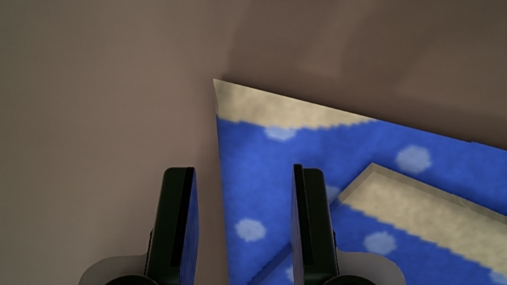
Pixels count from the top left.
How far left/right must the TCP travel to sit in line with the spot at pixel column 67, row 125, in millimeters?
52 mm left, more or less.
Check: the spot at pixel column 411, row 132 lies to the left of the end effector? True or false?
false
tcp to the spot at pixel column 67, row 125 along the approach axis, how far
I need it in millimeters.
That'd be 34 mm.
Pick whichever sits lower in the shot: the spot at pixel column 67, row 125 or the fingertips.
In the shot, the fingertips appear lower than the spot at pixel column 67, row 125.
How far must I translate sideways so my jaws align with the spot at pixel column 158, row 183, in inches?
1.0 in left to line up with the spot at pixel column 158, row 183.
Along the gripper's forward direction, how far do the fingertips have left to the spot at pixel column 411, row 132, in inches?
Around 0.6 in forward.
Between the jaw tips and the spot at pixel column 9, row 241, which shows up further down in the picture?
In the picture, the spot at pixel column 9, row 241 appears further down.
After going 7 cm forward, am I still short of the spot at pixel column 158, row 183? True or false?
false
